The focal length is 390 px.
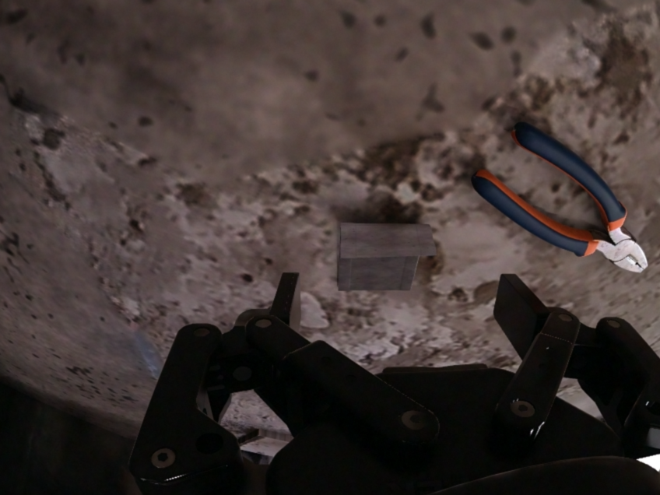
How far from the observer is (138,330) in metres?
0.340

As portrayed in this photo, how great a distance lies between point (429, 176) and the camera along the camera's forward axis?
0.717 ft

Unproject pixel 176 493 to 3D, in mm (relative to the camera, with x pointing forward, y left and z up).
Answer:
(62, 31, -48)

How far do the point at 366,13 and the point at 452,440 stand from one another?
0.172 metres

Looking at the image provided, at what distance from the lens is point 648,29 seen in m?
0.140

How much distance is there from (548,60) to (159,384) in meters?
0.218

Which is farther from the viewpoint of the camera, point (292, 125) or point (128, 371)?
point (128, 371)

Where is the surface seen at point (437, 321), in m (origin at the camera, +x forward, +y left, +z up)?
(0.314, -0.089, -0.062)

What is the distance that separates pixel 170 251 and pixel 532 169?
24.9 cm

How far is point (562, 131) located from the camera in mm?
191

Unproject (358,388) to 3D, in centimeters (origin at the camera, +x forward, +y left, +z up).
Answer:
(8.2, -0.6, -3.1)

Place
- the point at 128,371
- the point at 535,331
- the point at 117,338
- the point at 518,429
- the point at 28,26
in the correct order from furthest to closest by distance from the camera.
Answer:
the point at 128,371 → the point at 117,338 → the point at 28,26 → the point at 535,331 → the point at 518,429

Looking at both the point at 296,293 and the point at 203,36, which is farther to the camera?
the point at 203,36

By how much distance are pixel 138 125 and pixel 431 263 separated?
21.0 centimetres

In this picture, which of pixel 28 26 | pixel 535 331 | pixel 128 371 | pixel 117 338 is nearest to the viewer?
pixel 535 331

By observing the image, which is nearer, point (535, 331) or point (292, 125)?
point (535, 331)

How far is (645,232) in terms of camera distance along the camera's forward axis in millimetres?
239

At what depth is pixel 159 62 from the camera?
0.173 m

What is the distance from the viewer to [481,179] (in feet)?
0.657

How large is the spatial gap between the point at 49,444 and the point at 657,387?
769mm

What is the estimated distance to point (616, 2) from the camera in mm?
135

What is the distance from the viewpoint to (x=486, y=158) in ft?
0.682

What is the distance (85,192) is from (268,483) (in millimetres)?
241
